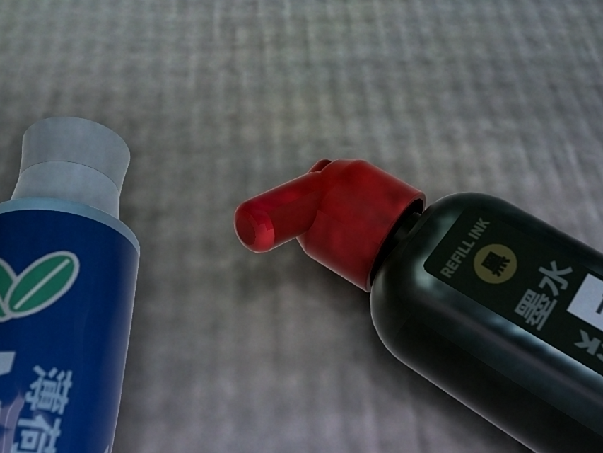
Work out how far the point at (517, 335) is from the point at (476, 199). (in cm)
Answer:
3.7
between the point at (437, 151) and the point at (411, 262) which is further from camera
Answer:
point at (437, 151)
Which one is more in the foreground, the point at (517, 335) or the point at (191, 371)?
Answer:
point at (517, 335)
